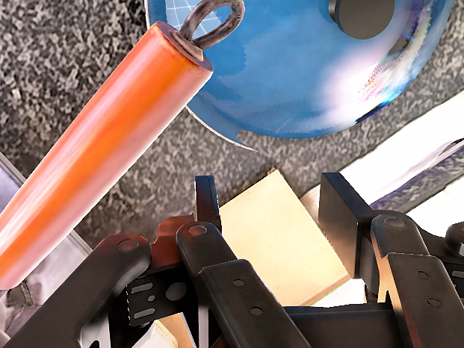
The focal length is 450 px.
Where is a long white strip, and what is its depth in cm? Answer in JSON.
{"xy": [453, 123], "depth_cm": 47.1}
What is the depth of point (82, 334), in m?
0.09
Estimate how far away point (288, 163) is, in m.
0.49
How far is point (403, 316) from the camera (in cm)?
8.5
